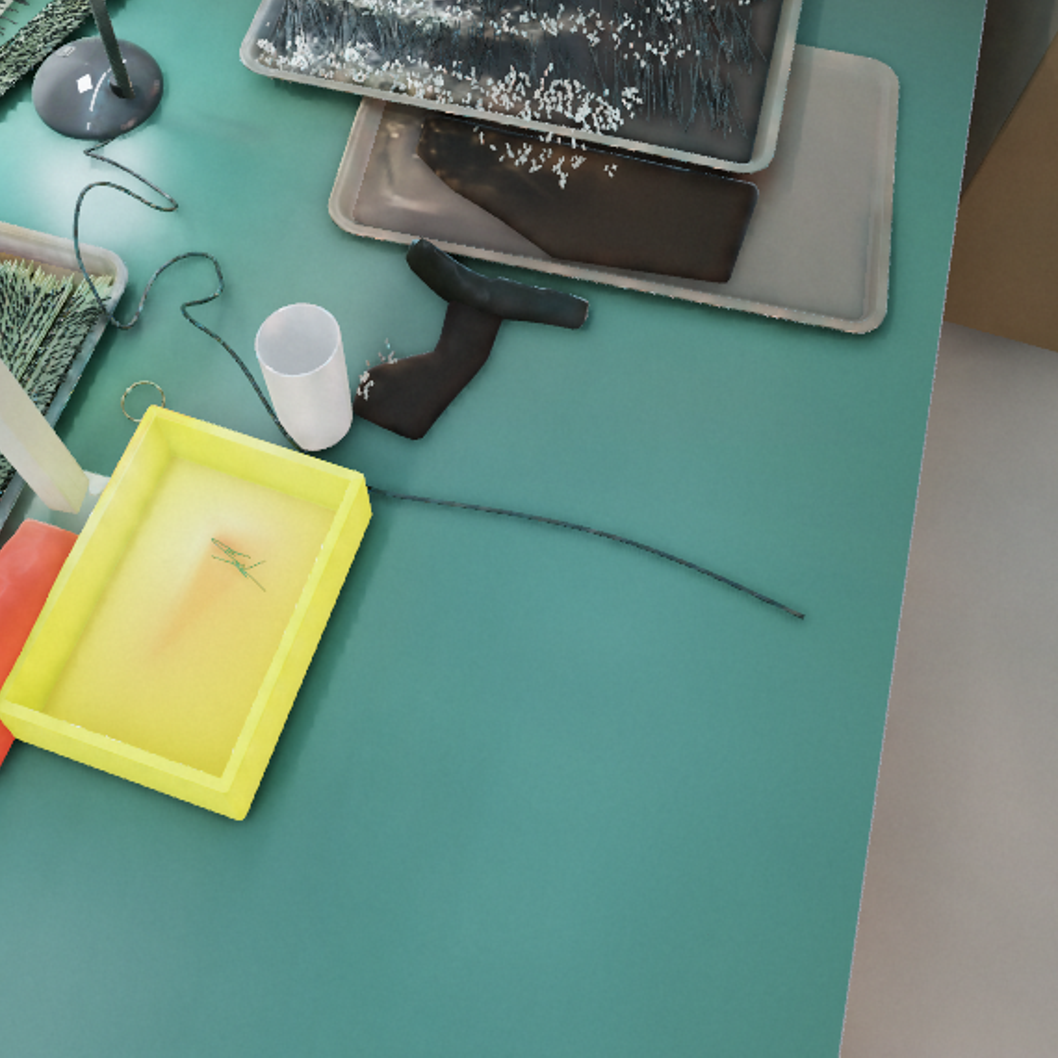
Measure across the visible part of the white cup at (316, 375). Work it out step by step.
Actual span ≈ 7.4 cm
Edges: (265, 384), (347, 370)
Span in pixels = √((347 − 265)² + (384 − 370)²) = 83 px
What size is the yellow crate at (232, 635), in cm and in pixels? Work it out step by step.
Actual span ≈ 31.0 cm
Edges: (114, 773), (254, 438)
Span in pixels = √((254 − 114)² + (773 − 438)²) = 363 px
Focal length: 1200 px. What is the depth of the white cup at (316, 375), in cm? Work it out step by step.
Depth = focal length × actual span ÷ span in pixels = 1200 × 7.4 ÷ 83 = 107.0 cm
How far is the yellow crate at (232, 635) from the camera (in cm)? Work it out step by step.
Depth = focal length × actual span ÷ span in pixels = 1200 × 31.0 ÷ 363 = 102.5 cm
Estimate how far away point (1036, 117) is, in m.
1.68
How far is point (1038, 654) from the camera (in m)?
1.88
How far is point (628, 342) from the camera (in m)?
1.22
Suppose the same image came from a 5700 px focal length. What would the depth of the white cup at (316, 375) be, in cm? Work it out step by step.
Depth = focal length × actual span ÷ span in pixels = 5700 × 7.4 ÷ 83 = 508.2 cm
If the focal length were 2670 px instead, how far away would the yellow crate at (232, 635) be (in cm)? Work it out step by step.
Depth = focal length × actual span ÷ span in pixels = 2670 × 31.0 ÷ 363 = 228.0 cm
